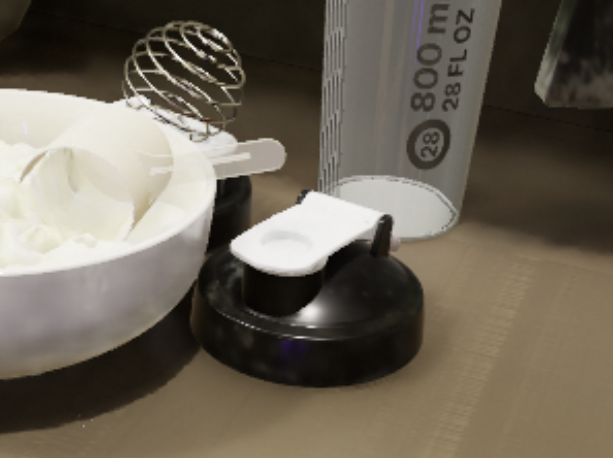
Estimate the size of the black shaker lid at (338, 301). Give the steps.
Physical span ≈ 9.4 cm
Edge pixels: (207, 260), (423, 328)
Apparent span = √((423 - 207)² + (328 - 260)²) = 226 px
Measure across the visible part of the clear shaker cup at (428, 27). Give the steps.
Physical span ≈ 8.0 cm
Edge pixels: (324, 10), (494, 38)
Apparent span = √((494 - 324)² + (38 - 10)²) = 172 px
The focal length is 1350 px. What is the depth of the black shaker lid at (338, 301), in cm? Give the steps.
Distance = focal length × physical span / apparent span = 1350 × 9.4 / 226 = 56.2 cm
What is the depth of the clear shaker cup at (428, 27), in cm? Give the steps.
Distance = focal length × physical span / apparent span = 1350 × 8.0 / 172 = 62.8 cm
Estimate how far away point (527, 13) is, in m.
0.803
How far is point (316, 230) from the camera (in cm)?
53.9
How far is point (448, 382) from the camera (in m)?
0.544
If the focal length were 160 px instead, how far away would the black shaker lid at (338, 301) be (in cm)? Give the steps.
Distance = focal length × physical span / apparent span = 160 × 9.4 / 226 = 6.7 cm
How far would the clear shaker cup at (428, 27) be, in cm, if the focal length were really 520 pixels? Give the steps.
Distance = focal length × physical span / apparent span = 520 × 8.0 / 172 = 24.2 cm
